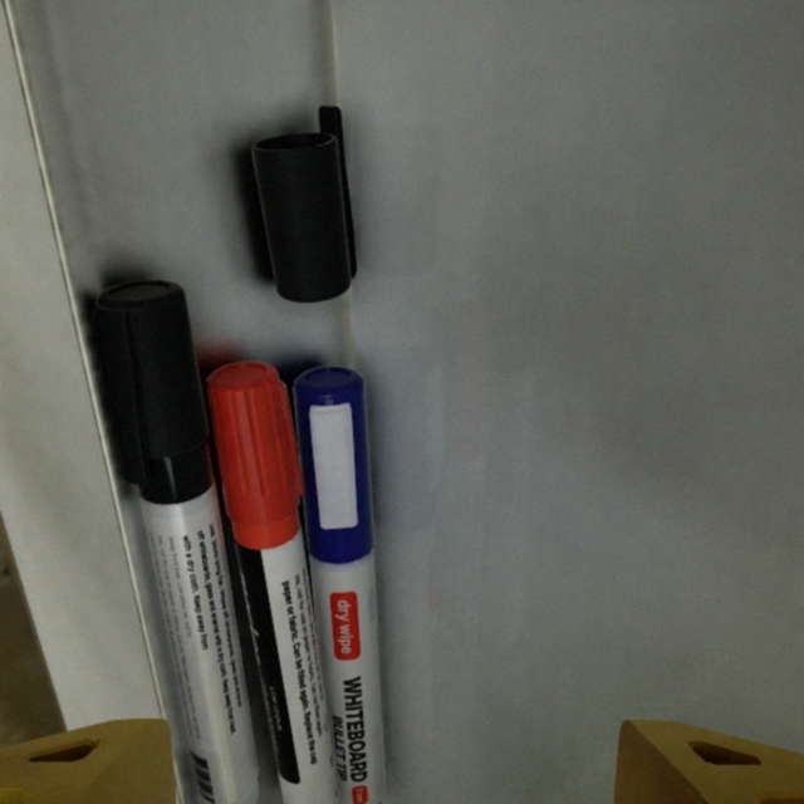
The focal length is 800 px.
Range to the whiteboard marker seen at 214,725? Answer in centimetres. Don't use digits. Eighteen centimetres.
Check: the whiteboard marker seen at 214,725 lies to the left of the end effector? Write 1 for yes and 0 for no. 1
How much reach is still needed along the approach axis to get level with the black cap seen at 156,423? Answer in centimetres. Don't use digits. Seven centimetres.
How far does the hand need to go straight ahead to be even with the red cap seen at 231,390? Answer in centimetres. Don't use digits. Eight centimetres.
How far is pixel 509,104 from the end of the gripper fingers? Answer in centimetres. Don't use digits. Ten centimetres.
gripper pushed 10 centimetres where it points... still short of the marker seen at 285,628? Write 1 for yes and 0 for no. 0
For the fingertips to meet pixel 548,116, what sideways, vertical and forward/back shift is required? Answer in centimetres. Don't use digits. Two centimetres to the right, seven centimetres up, five centimetres forward.
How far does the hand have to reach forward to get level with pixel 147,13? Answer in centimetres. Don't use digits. Eight centimetres.
